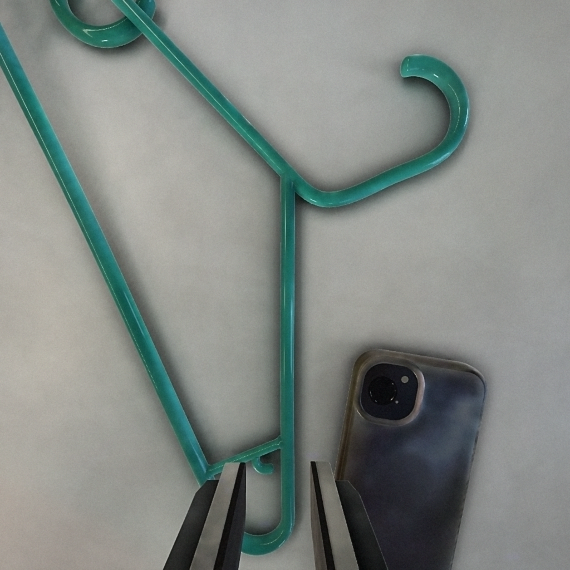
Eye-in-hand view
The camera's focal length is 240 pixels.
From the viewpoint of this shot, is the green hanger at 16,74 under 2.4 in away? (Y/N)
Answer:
N
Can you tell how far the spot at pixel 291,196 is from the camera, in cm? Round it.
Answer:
14 cm
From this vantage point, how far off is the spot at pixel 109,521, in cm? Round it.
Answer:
16 cm
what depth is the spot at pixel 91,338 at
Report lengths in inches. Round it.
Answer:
6 in
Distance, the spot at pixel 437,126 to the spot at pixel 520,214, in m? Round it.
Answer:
0.07 m
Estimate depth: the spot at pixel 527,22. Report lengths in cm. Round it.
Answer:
14 cm
